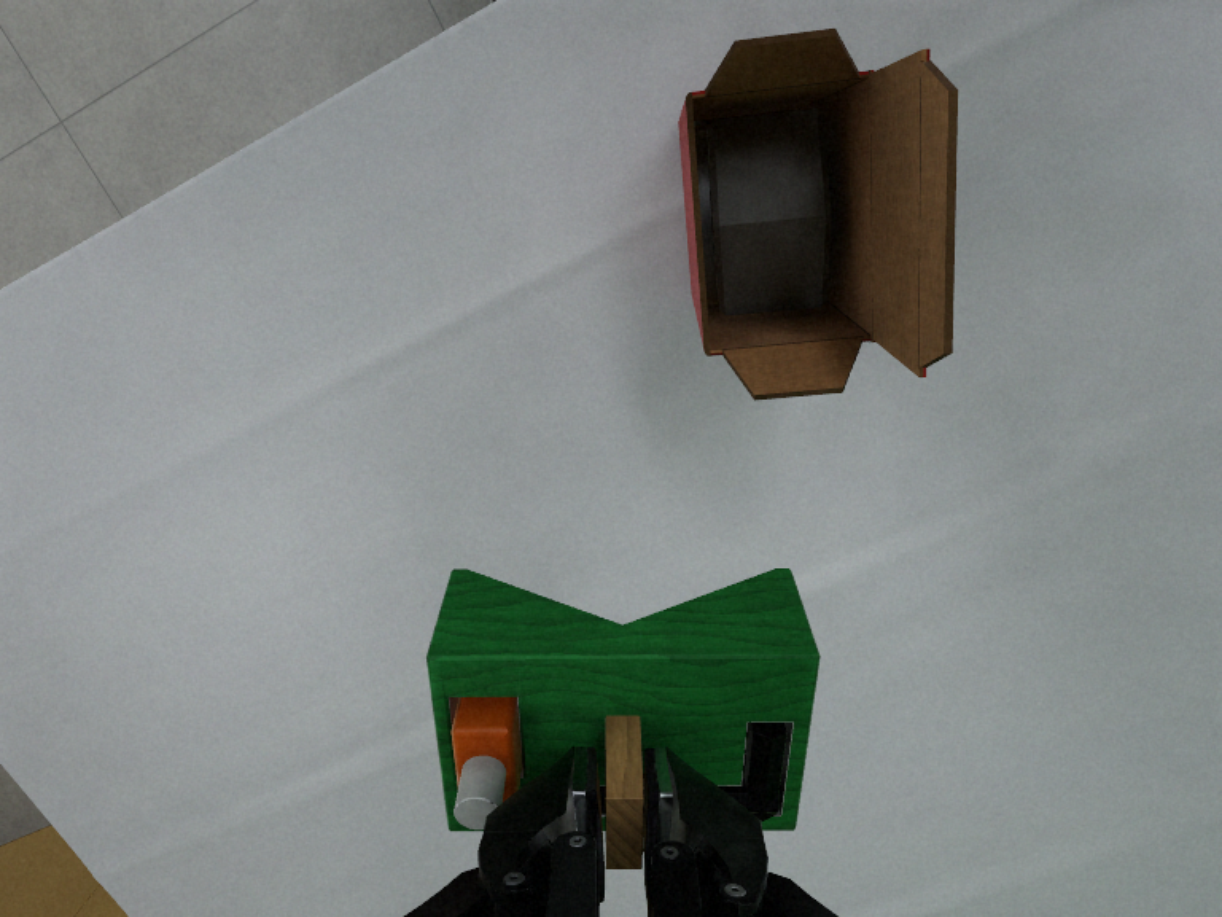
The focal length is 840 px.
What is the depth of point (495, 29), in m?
0.449
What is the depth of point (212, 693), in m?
0.601
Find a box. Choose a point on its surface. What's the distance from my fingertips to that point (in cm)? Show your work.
Where the fingertips would meet: pixel (623, 803), depth ~ 19.3 cm
Box: pixel (888, 241), depth ~ 29.1 cm
Ahead = object depth - fingertip depth = 29.1 - 19.3 = 9.8 cm
Right of the fingertips ~ 9.4 cm
Down from the fingertips ~ -15.4 cm
Straight-line distance = sqrt(ahead**2 + right**2 + down**2) = sqrt(9.8**2 + 9.4**2 + (-15.4)**2) = 20.5 cm
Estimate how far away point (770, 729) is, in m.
0.197
